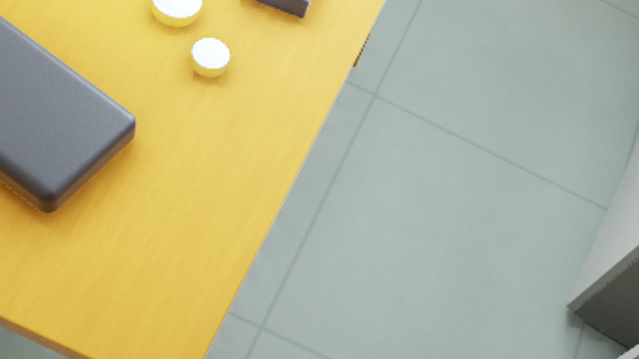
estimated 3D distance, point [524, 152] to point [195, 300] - 145 centimeters
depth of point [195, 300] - 98 centimeters
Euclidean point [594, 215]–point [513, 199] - 21 centimeters
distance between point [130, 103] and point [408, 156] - 120 centimeters
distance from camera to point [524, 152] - 228 centimeters
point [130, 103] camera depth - 107 centimeters
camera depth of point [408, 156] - 220 centimeters
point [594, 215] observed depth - 224 centimeters
